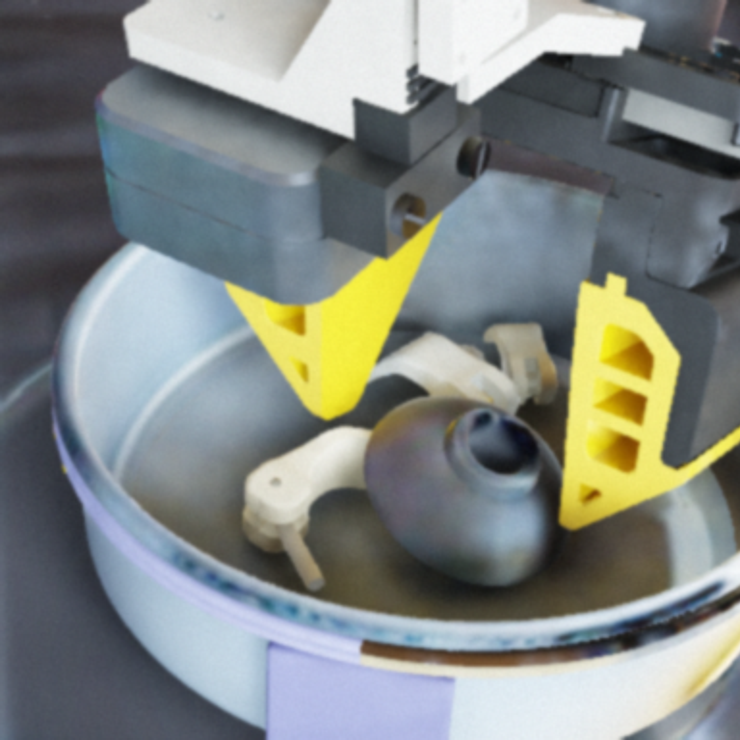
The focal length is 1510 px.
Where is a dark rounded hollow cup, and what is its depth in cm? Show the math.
Pixel: (448, 446)
Opposite edges: (391, 411), (548, 568)
Apparent size = √((548 - 391)² + (568 - 411)²) = 222 px
Actual size ≈ 4.6 cm
Distance from the camera = focal length × actual size / apparent size = 1510 × 4.6 / 222 = 31.3 cm
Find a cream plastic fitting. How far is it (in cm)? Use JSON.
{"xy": [519, 349], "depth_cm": 35.8}
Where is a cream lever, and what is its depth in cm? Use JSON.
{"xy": [276, 486], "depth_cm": 30.5}
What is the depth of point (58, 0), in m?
0.523
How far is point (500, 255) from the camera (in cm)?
37.5
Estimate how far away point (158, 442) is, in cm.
33.6
